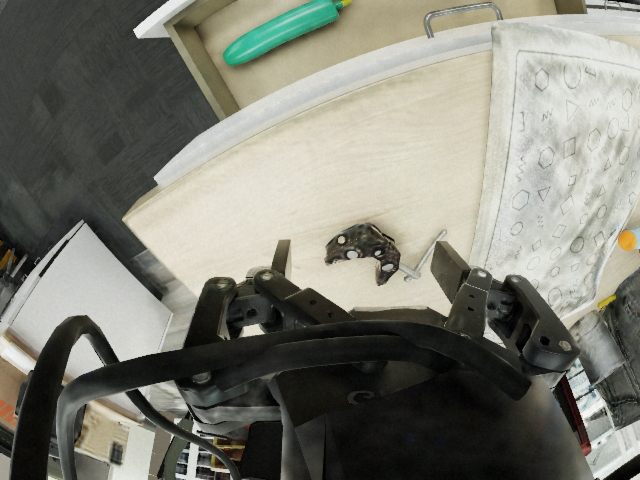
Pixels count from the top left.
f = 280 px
* **forward reach from the fingertips to the green plastic bottle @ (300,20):** 28 centimetres
* **alignment offset from the gripper's centerline to the green plastic bottle:** left 5 centimetres; up 23 centimetres
* **Euclidean distance to pixel (276,49) from fingertips:** 39 centimetres
* **pixel (251,52) offset above or below gripper aim (wrist camera):** up 19 centimetres
* **pixel (412,100) sideways distance from gripper:** right 4 centimetres
